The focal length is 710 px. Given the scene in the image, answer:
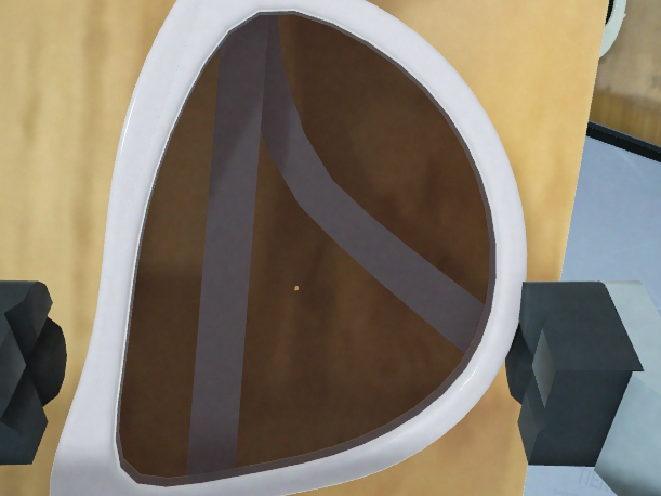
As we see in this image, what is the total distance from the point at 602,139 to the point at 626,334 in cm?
31.1

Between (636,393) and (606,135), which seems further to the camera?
(606,135)

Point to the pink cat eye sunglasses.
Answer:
[385,301]

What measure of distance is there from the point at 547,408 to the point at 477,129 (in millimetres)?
34

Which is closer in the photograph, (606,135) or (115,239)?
(115,239)

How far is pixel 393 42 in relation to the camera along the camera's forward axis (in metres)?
0.083

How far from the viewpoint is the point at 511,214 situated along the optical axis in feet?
0.291

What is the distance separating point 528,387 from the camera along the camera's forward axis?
0.293 feet

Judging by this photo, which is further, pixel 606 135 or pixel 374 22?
pixel 606 135

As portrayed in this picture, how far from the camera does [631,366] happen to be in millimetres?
78

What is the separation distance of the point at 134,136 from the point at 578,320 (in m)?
0.056

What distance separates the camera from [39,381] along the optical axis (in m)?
0.093

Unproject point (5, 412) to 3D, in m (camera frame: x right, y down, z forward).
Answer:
(-0.038, 0.019, 0.085)

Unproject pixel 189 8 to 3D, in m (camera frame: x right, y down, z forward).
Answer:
(-0.016, -0.027, 0.080)

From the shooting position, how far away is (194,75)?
0.268ft

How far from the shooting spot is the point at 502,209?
89 mm

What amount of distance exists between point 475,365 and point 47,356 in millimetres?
56

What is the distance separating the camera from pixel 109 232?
0.084 meters
